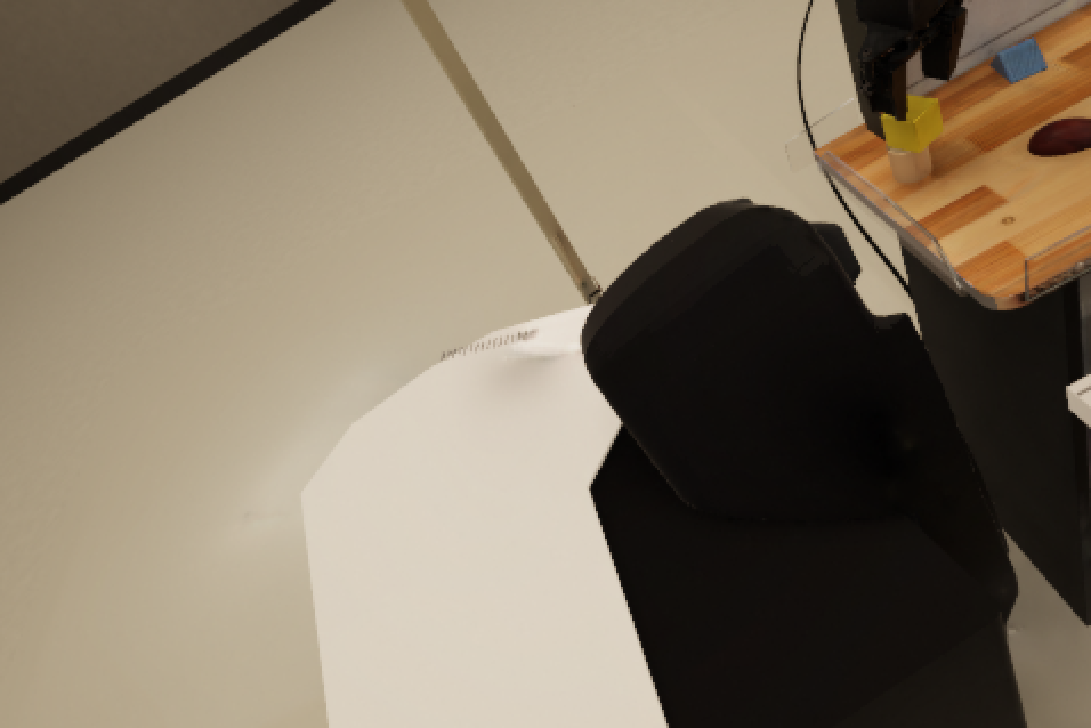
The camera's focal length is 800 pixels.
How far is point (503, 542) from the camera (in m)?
0.622
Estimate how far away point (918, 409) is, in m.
0.468
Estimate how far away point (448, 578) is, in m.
0.621
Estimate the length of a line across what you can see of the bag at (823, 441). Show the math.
True size ≈ 17.2 cm
Endpoints: (724, 517), (931, 359)
Apparent size = √((931 - 724)² + (517 - 359)²) = 260 px
